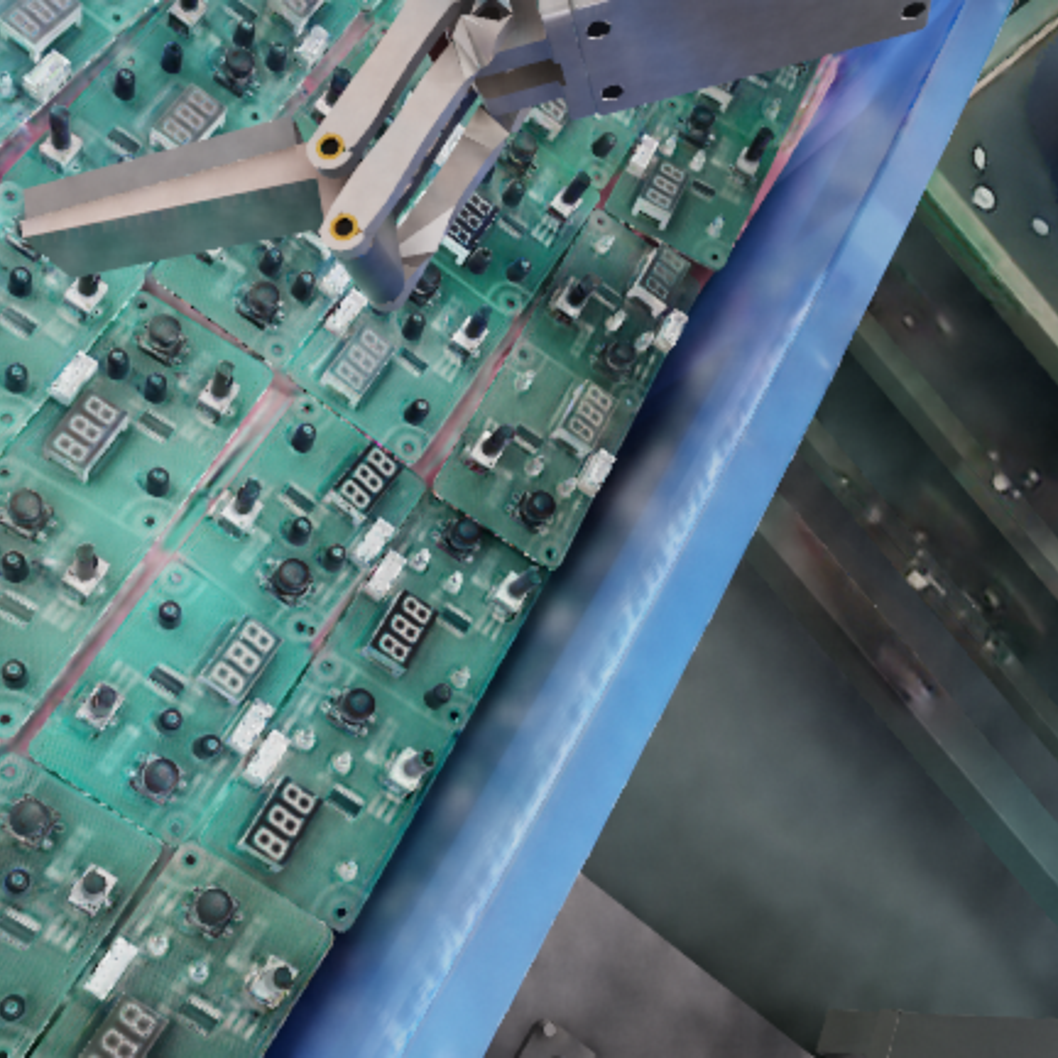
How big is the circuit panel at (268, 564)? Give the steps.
True size ≈ 13.8 cm
Opposite edges: (100, 801), (362, 435)
Size in pixels = √((362 - 100)² + (801 - 435)²) = 450 px
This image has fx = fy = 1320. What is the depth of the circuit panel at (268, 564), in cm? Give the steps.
Distance = focal length · true size / size in pixels = 1320 · 13.8 / 450 = 40.5 cm
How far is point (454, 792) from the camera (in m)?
0.389
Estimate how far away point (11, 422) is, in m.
0.390
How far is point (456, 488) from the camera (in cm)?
43.8
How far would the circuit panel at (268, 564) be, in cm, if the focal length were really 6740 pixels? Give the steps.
Distance = focal length · true size / size in pixels = 6740 · 13.8 / 450 = 206.7 cm
